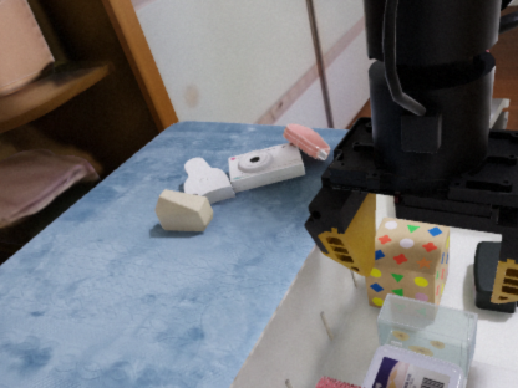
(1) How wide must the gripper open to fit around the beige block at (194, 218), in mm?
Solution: 45 millimetres.
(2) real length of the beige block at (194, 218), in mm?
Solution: 64 millimetres.
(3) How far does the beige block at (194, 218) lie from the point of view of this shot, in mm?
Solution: 505 millimetres.
